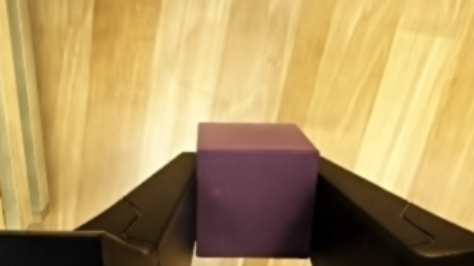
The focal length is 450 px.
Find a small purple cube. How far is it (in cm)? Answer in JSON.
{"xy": [256, 158], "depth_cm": 9.2}
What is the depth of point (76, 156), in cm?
20.0
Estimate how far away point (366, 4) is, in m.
0.178
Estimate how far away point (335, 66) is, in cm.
18.6
